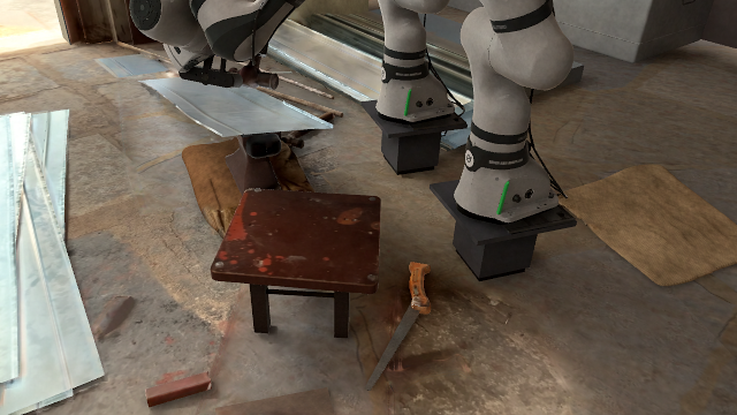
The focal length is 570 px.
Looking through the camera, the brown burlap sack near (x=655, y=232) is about 1.46 m away.
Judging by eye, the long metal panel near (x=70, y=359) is 1.06 m from the camera.
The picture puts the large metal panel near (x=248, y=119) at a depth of 1.33 m.
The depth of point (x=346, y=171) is 1.70 m.
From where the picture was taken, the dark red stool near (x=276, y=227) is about 1.11 m away.
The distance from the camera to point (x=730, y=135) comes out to 2.01 m.
